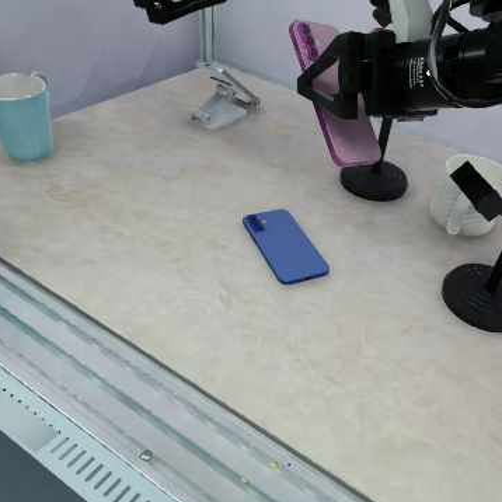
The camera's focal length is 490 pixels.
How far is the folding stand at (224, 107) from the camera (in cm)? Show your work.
True size ≈ 9.2 cm
Edge pixels: (214, 130), (235, 86)
Apparent size = √((235 − 214)² + (130 − 86)²) = 49 px
Depth = focal length × true size ÷ apparent size = 490 × 9.2 ÷ 49 = 92.0 cm
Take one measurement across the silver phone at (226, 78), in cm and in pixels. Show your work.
True size ≈ 15.0 cm
Edge pixels: (195, 58), (260, 101)
Apparent size = √((260 − 195)² + (101 − 58)²) = 78 px
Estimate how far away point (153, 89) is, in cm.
99.4
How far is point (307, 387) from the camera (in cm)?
50.2
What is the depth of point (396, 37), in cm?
40.6
